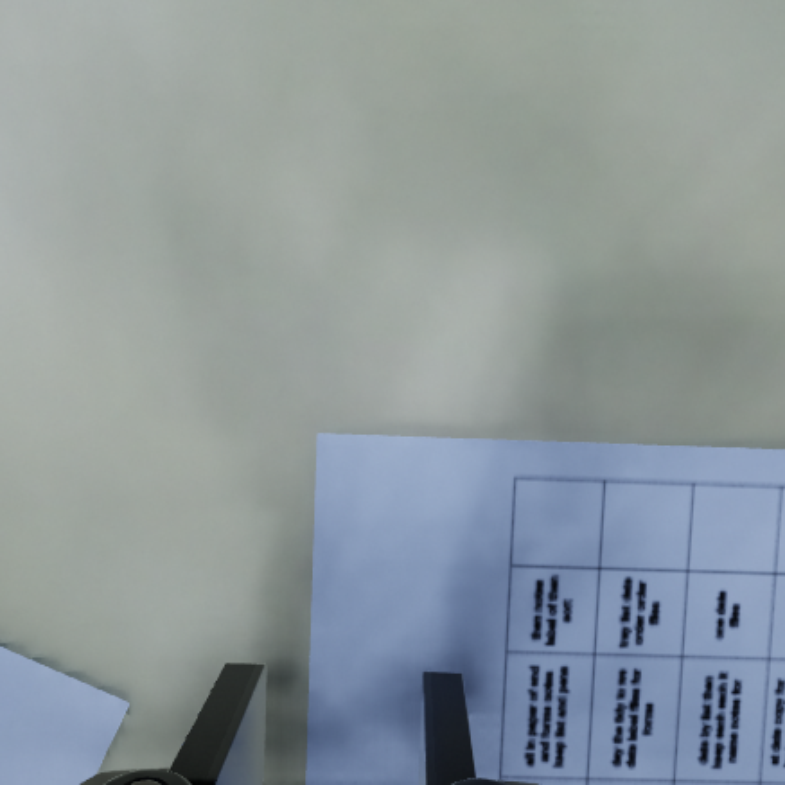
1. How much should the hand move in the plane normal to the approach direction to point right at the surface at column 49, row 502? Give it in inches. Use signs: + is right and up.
(-2.1, 1.4)
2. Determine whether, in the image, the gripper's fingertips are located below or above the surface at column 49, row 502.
below
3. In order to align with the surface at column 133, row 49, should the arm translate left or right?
left
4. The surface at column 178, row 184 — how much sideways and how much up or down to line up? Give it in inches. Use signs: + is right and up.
(-1.1, 3.6)
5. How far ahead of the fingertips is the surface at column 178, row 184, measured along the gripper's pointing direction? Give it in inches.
0.4
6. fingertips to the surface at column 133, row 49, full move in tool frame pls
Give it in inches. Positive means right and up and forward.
(-1.4, 4.5, 0.4)
